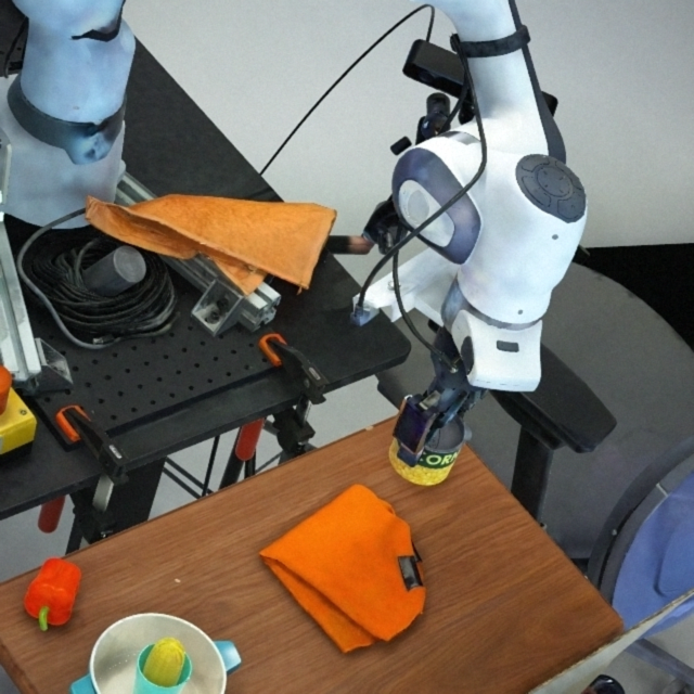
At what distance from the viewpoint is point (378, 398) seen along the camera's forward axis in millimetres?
3027

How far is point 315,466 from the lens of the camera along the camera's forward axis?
186.4 centimetres

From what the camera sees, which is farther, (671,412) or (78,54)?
(671,412)

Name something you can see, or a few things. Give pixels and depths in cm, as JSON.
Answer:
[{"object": "orange folded cloth", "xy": [325, 557], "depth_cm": 175.7}, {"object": "pale flat panel", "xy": [582, 669], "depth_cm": 167.2}, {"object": "black cable coil", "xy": [69, 274], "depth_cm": 190.4}, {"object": "grey cylinder", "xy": [125, 260], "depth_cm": 189.1}, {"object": "small tin can", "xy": [441, 465], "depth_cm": 170.1}]

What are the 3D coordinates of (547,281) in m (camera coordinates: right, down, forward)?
(0.175, -0.057, 1.512)

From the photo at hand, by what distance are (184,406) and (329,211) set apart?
324 mm

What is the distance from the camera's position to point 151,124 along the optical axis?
2200 millimetres

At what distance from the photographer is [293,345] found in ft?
6.525

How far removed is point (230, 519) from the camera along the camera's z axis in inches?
70.13

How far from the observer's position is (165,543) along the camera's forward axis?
1.737 m

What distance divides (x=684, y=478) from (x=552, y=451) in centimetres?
15.9

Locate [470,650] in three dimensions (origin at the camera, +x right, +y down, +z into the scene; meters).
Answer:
(0.124, 0.306, 1.751)

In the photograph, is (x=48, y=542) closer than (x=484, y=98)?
No

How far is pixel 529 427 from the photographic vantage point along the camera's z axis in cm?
202.3

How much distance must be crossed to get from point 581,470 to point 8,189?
2.899ft

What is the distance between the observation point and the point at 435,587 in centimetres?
179.5

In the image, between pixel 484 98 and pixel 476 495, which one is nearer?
pixel 484 98

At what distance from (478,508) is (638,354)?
694mm
